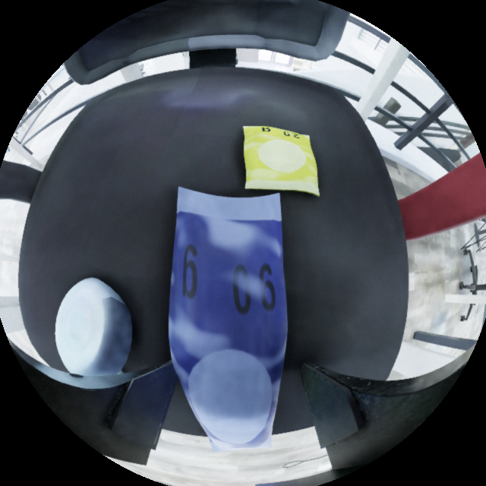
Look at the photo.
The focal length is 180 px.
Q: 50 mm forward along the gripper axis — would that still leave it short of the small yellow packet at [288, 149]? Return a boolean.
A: True
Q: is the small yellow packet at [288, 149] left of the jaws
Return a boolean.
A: False
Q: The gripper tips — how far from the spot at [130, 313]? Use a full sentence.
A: The Euclidean distance from the gripper fingertips to the spot at [130, 313] is 84 mm.
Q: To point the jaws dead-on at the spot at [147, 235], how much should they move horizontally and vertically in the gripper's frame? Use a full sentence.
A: In its own frame, the gripper should go toward the spot at [147, 235] by 66 mm to the left and 75 mm up.
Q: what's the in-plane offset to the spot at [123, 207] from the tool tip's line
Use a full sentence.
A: Relative to where the gripper currently aims, the spot at [123, 207] lies 96 mm to the left and 96 mm up.
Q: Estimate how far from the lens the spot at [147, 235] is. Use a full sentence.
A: The spot at [147, 235] is at a depth of 116 mm.
